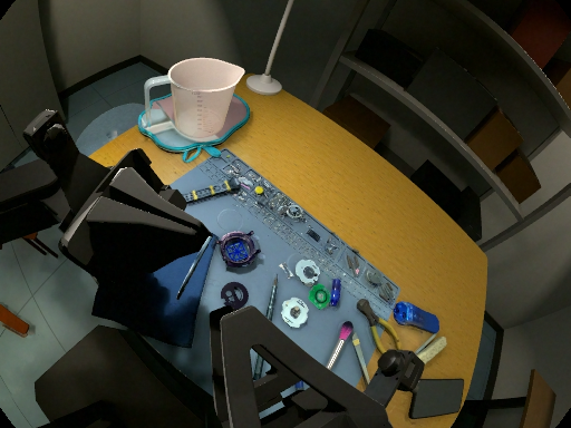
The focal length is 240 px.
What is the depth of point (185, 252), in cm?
12.9
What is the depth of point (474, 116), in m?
0.60
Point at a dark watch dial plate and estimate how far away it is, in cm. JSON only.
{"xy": [243, 303], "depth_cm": 30.0}
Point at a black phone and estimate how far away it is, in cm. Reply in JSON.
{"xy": [446, 402], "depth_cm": 27.6}
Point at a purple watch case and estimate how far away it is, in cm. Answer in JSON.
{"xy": [238, 247], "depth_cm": 33.7}
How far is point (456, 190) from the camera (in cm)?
100.7
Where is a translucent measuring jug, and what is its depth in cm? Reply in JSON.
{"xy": [191, 107], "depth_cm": 34.3}
